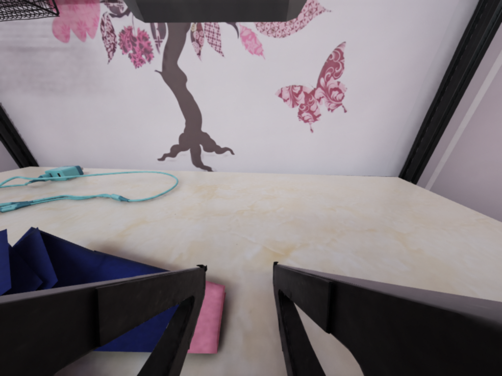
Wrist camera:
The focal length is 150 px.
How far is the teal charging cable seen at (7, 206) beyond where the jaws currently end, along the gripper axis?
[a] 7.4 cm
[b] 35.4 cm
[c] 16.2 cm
[c]
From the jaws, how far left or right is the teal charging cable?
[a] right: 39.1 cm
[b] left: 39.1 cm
[b]
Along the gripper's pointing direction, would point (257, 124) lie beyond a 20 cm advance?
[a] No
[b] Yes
[b]
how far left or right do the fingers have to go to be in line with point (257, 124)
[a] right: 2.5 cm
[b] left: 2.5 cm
[a]
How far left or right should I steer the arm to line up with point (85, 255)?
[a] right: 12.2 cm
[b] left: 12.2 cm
[b]
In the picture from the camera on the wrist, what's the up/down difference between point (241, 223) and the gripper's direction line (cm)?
Up: 0.6 cm.
